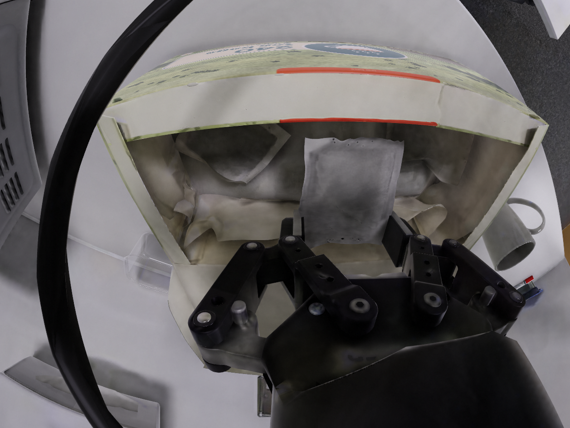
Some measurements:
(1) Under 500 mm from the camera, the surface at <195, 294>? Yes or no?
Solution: yes
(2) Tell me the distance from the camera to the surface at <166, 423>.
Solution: about 272 mm
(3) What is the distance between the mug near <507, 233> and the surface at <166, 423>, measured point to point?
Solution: about 573 mm
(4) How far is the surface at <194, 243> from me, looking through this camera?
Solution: about 194 mm
